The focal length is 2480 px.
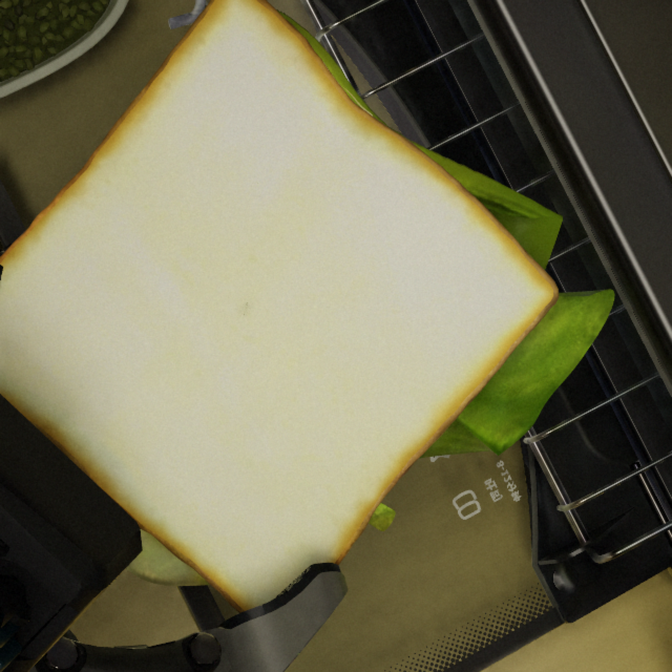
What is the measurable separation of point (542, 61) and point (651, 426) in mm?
191

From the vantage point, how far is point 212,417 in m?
0.589

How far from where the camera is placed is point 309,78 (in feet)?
1.924

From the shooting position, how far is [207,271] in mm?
589

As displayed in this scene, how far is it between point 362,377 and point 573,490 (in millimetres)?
185

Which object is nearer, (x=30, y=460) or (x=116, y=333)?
(x=30, y=460)

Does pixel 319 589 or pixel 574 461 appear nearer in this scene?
pixel 319 589

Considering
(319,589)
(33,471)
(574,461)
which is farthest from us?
(574,461)

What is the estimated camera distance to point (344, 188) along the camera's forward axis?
23.11 inches

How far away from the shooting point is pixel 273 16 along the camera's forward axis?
58.7cm

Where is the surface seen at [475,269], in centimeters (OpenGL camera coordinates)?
(3.3, 1.6, -58.4)

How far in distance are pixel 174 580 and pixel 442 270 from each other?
0.101 m

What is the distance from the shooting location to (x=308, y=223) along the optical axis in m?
0.587

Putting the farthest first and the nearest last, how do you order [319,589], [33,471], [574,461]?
[574,461] > [319,589] > [33,471]

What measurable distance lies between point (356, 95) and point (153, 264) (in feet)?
0.207

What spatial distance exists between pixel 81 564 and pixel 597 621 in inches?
14.71

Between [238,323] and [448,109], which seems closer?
[238,323]

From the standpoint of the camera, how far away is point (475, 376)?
0.586 metres

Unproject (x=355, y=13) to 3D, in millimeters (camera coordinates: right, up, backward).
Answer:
(6, 94, -726)

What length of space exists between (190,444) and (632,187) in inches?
4.88

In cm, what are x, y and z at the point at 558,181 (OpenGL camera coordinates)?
(6.9, 4.8, -76.7)

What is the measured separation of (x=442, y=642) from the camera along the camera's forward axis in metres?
0.742

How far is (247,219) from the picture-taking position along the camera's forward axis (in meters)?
0.588
